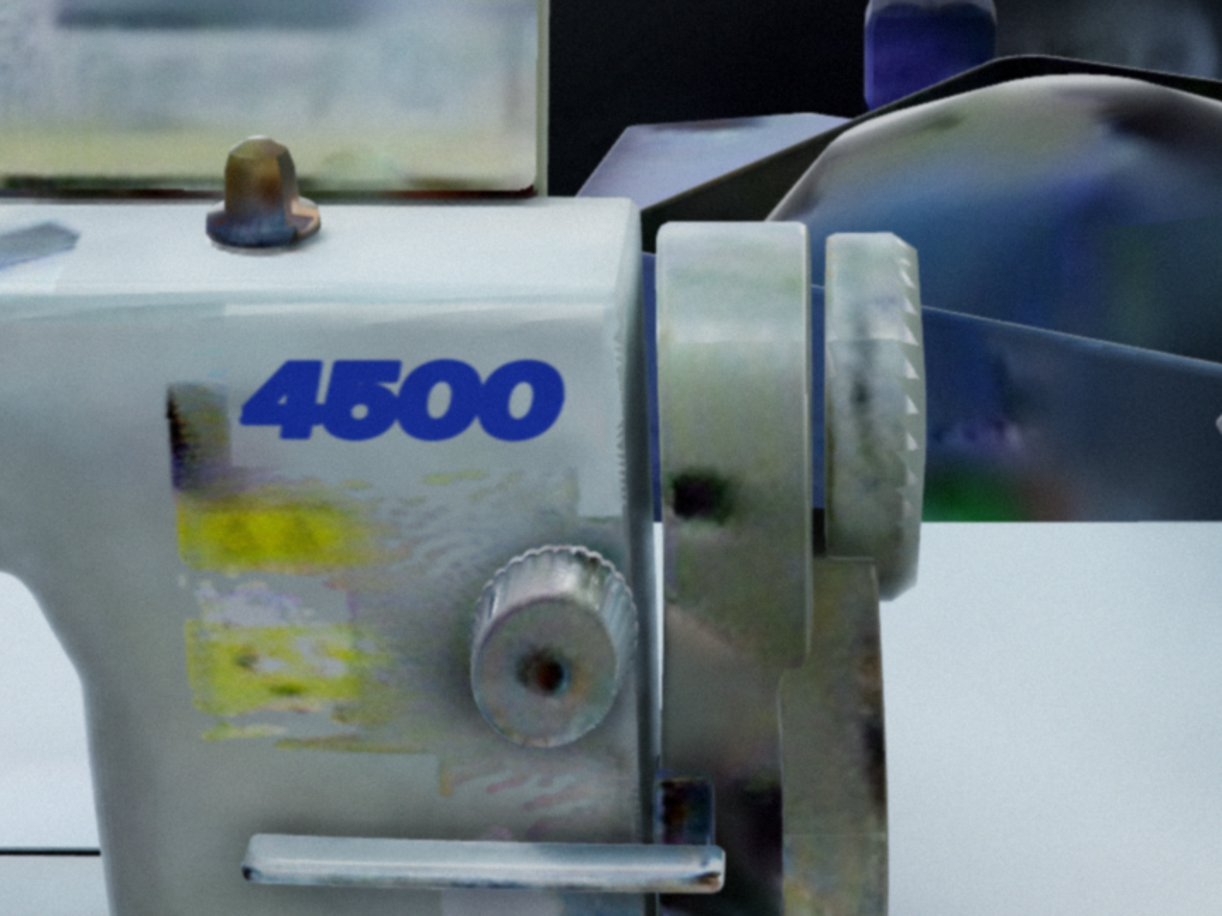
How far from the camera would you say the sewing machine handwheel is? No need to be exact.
0.84 m.

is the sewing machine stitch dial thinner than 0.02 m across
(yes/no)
No.

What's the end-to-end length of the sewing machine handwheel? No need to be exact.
0.08 m.

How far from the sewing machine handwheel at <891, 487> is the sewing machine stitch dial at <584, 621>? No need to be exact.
0.08 m.

